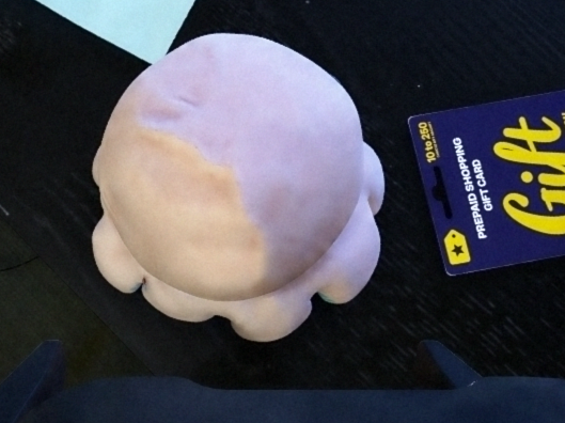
How far is the stuffed octopus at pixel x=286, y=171 displaced sideways from the gripper fingers?
=> right 20 mm
Is the gift card at pixel x=517, y=186 inside 100 mm of the manipulator's finger tips?
=> no
Is the fingertip distance to pixel x=443, y=68 shorter than 200 mm?
=> no
My camera shows the stuffed octopus; should I move up or down in this frame to point straight at it?
=> up
